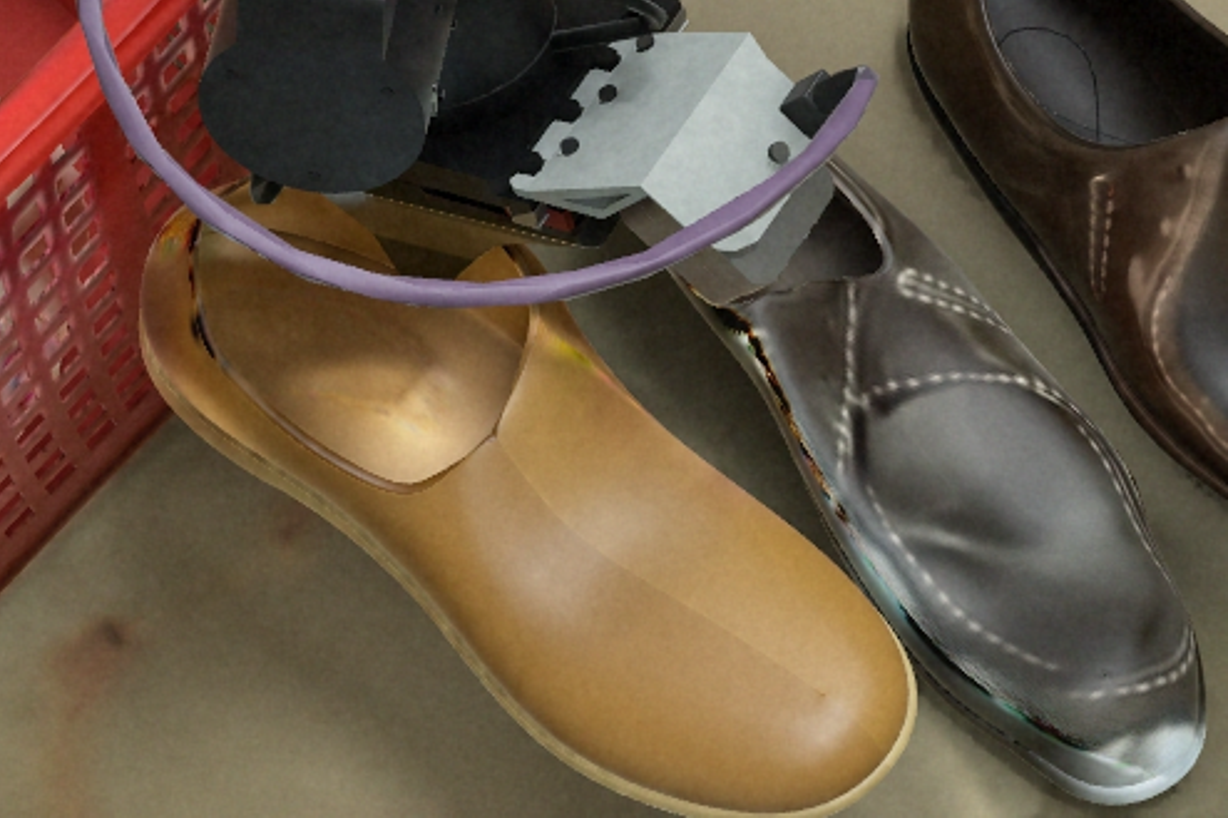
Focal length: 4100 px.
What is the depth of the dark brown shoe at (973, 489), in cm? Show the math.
True size ≈ 9.2 cm
Edges: (850, 573), (1086, 413)
Size in pixels = √((1086 - 850)² + (573 - 413)²) = 285 px
Distance from the camera = focal length · true size / size in pixels = 4100 · 9.2 / 285 = 132.4 cm
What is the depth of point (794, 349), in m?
1.261
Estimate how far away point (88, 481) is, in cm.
132.8
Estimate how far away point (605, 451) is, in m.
1.159
